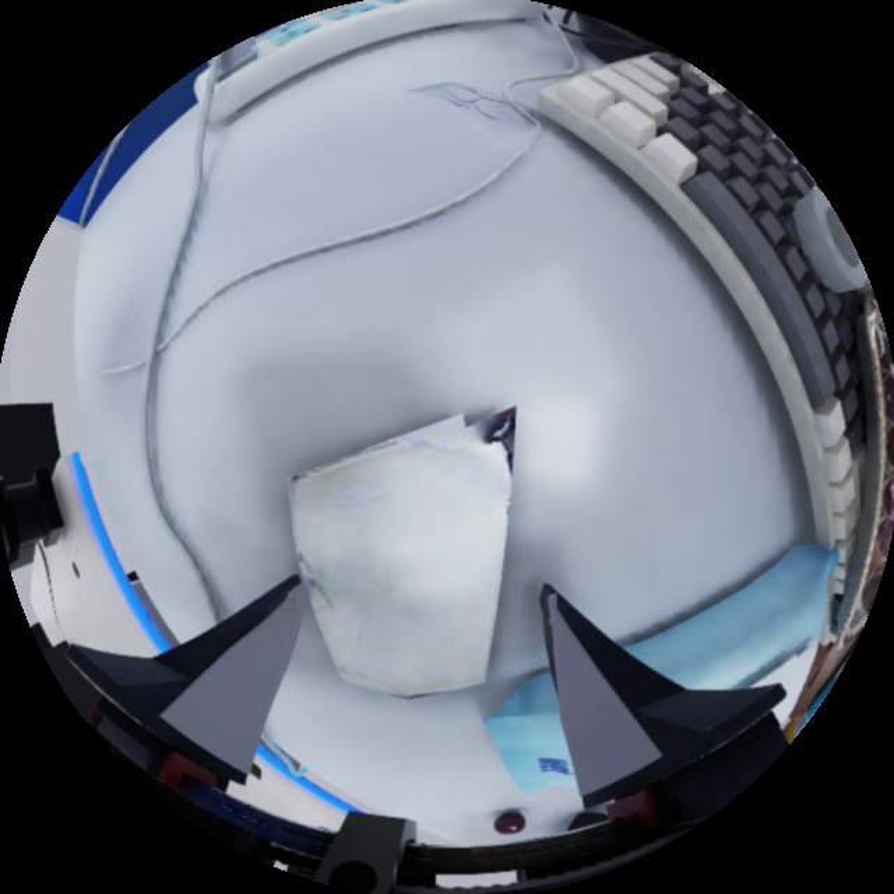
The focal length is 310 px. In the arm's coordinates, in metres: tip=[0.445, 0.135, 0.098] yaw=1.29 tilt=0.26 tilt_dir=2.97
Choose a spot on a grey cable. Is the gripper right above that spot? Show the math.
Grey cable: at (194, 563)
Where the gripper would land: (418, 591)
Gap right in the picture ≈ -0.118 m
Gap up in the picture ≈ -0.011 m (measured in the arm's xy plane; from this camera angle, the point appears above the landing spot)
Picture right, in the arm's axes = (cos(yaw), sin(yaw)) = (cos(1.29), sin(1.29)) = (0.277, 0.961)
Picture up, in the arm's axes = (-sin(yaw), cos(yaw)) = (-0.961, 0.277)
Move = gap right × picture right + gap up × picture up = -0.118 × (0.277, 0.961) + (-0.011) × (-0.961, 0.277) = (-0.022, -0.116) m
New position = tip + move = (0.445, 0.135) + (-0.022, -0.116) = (0.423, 0.019) m
Length of the move = √((-0.022)² + (-0.116)²) = 0.118 m
Lined up (within 0.02 m)? 0.118 ≥ 0.02, so no
